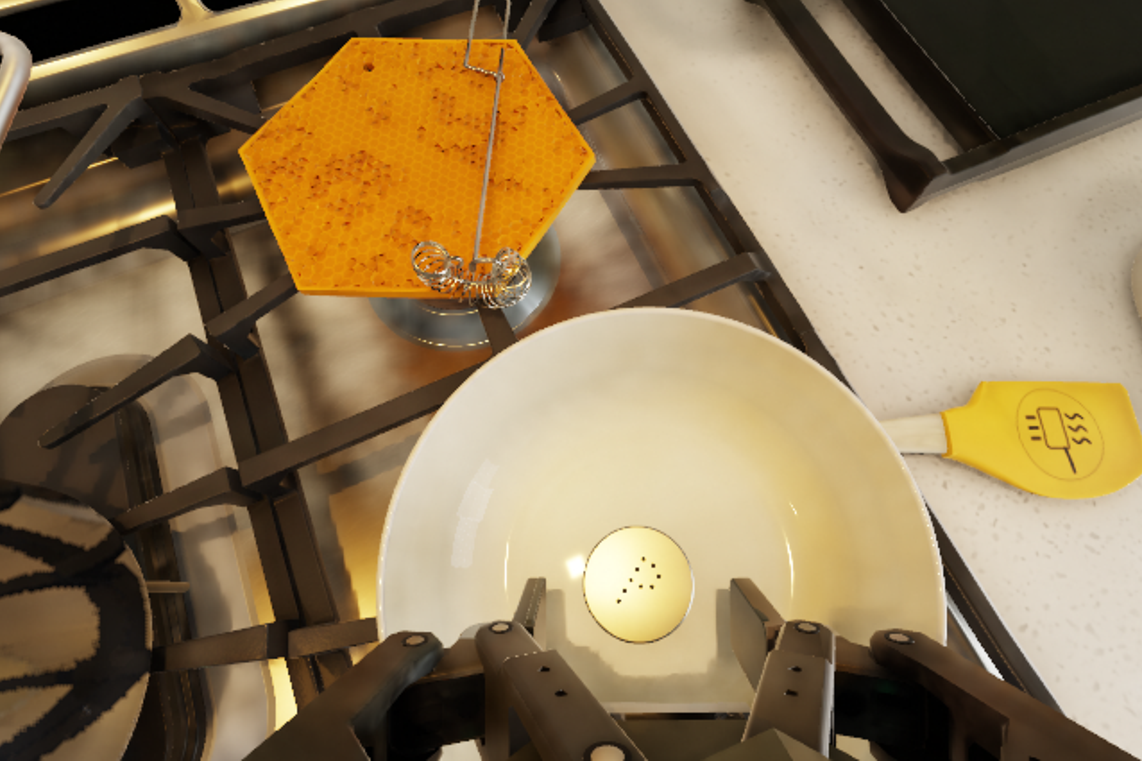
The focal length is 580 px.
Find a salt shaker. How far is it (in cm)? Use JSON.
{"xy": [620, 568], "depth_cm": 16.4}
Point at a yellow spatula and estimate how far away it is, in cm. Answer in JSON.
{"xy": [1035, 436], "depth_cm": 29.7}
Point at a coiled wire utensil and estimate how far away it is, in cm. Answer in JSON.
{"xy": [505, 271], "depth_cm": 25.3}
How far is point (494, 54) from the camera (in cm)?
33.8
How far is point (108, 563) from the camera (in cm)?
21.8
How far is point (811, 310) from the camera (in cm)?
33.7
